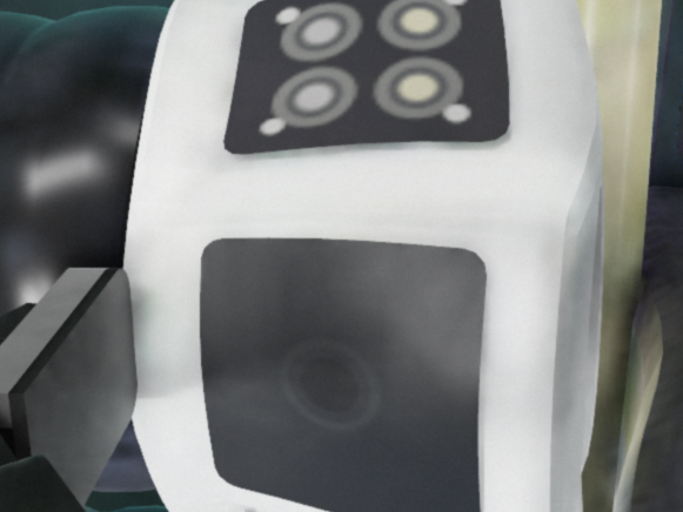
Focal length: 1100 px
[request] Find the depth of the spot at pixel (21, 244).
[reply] The spot at pixel (21, 244) sits about 6.3 in away.
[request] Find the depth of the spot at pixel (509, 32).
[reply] I'd estimate 6.1 in.
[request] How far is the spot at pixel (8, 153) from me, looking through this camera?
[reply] Estimated at 6.4 in.
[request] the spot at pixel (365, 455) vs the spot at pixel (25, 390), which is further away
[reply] The spot at pixel (365, 455) is the more distant one.
